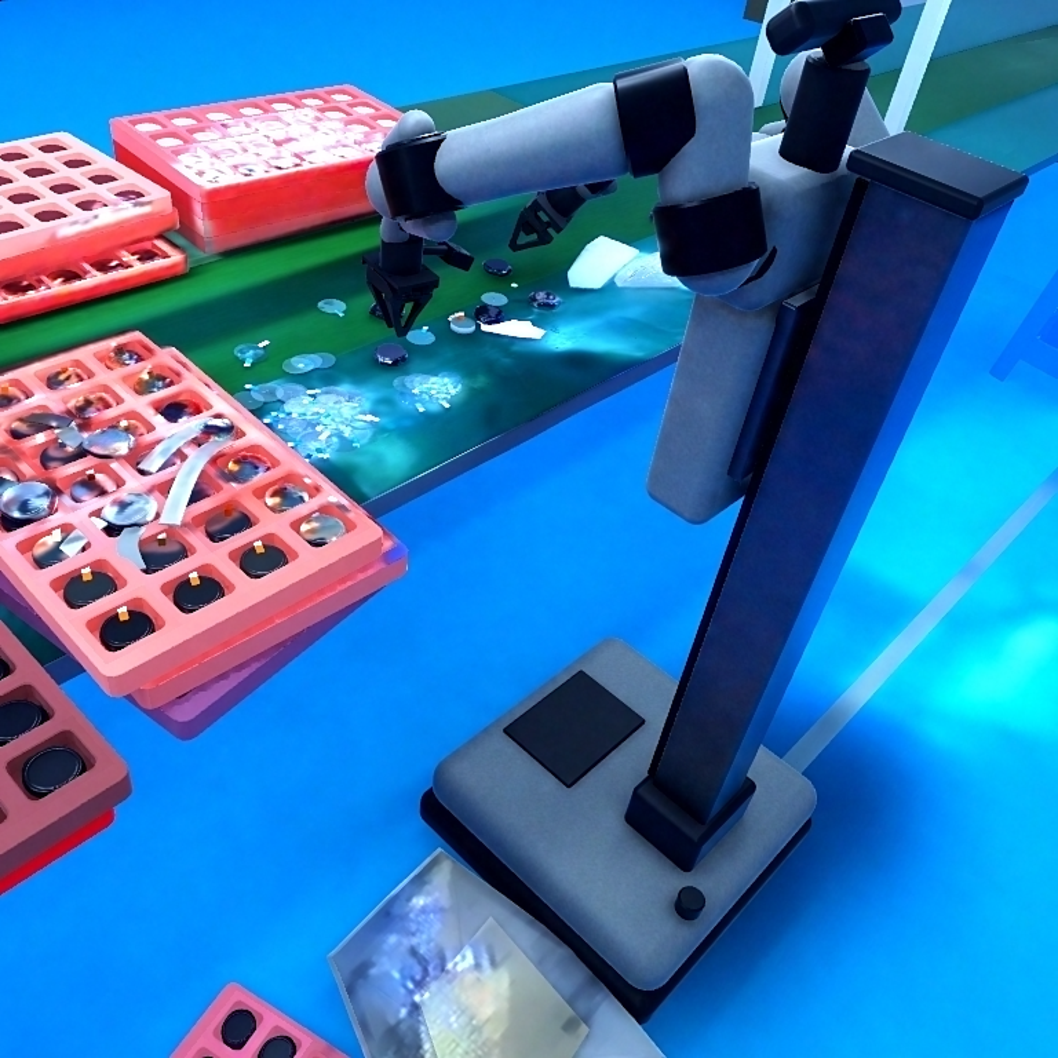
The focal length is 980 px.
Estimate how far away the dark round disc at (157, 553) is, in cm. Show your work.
Physical span ≈ 4.1 cm
Edge pixels: (143, 561), (180, 542)
Span in the image = √((180 - 143)² + (561 - 542)²) = 42 px
Distance = focal length · physical span / span in the image = 980 · 4.1 / 42 = 95.7 cm
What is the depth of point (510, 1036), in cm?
134.7
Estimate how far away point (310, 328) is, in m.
1.48
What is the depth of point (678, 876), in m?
1.46
